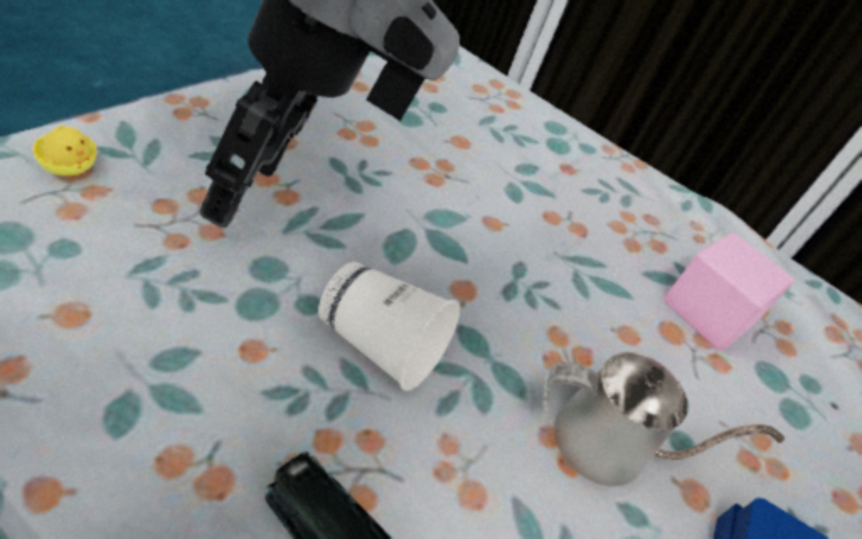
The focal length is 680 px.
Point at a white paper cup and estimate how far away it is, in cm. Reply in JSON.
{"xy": [388, 336], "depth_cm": 48.2}
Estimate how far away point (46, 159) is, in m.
0.56
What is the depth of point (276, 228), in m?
0.60
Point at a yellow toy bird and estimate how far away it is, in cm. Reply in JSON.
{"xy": [59, 138], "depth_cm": 55.5}
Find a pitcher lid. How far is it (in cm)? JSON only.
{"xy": [647, 388], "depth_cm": 47.6}
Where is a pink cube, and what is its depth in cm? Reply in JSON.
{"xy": [731, 295], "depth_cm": 61.3}
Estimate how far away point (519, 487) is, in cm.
48.5
